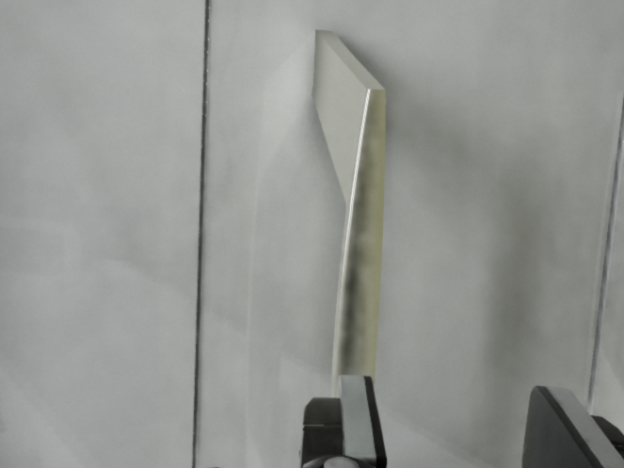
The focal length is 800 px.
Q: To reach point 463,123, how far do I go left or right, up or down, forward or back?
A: 24 millimeters to the right / 51 millimeters up / 126 millimeters forward.
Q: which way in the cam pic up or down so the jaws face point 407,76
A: Up.
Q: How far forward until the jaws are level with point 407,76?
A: 110 millimeters.
